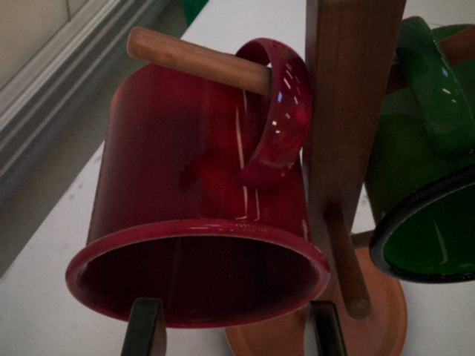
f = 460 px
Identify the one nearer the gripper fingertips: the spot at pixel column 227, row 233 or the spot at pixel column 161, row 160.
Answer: the spot at pixel column 227, row 233
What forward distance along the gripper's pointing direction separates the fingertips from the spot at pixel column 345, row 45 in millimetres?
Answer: 40 mm
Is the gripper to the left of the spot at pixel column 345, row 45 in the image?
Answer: yes
